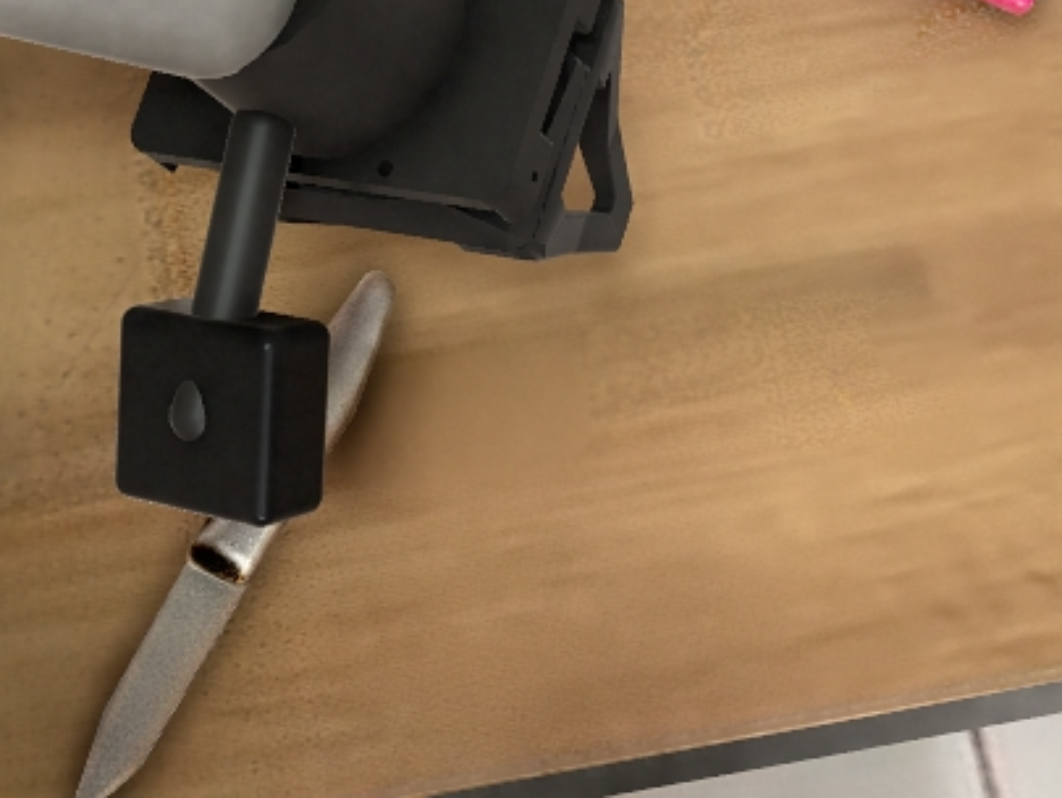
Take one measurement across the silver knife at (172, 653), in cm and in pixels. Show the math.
Real size ≈ 1.9 cm
Endpoints: (144, 637), (198, 668)
Size in the image = √((198 − 144)² + (668 − 637)²) = 62 px
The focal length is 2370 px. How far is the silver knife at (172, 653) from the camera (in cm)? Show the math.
Distance from the camera = focal length × real size / size in the image = 2370 × 1.9 / 62 = 72.6 cm
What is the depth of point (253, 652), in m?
0.71
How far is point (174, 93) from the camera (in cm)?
54.1
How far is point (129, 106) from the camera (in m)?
0.78
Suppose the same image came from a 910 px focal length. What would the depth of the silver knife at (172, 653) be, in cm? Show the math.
Distance from the camera = focal length × real size / size in the image = 910 × 1.9 / 62 = 27.9 cm
